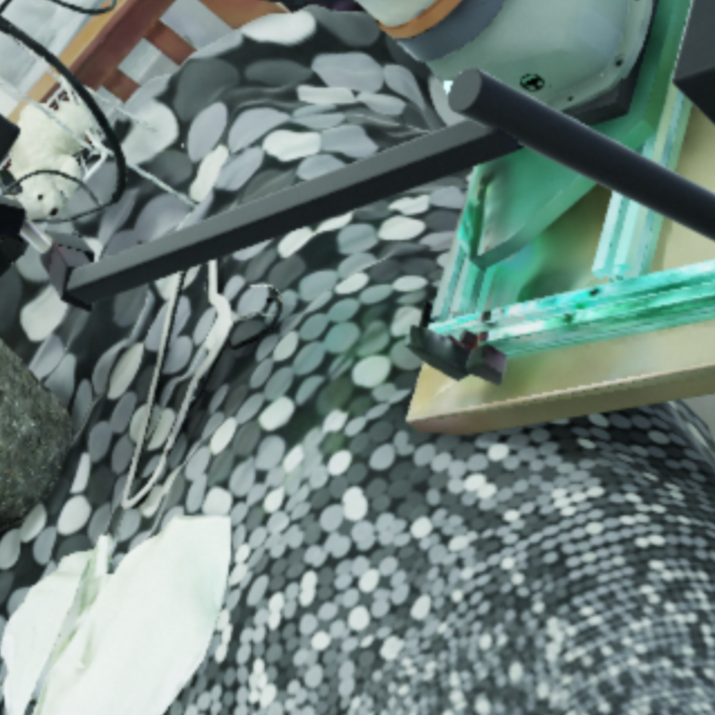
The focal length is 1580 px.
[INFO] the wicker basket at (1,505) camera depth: 2.03 meters.
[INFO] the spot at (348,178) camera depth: 1.01 meters.
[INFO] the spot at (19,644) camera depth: 1.68 meters.
